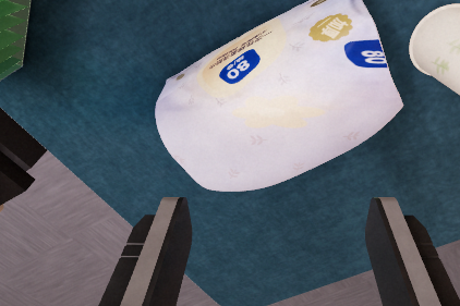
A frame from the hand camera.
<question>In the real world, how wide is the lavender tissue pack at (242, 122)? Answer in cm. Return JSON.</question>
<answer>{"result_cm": 13.3}</answer>
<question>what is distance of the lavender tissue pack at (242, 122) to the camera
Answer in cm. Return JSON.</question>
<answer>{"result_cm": 26.7}</answer>
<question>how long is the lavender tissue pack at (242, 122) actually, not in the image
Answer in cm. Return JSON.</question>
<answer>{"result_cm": 19.2}</answer>
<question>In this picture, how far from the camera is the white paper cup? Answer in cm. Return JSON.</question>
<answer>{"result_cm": 30.8}</answer>
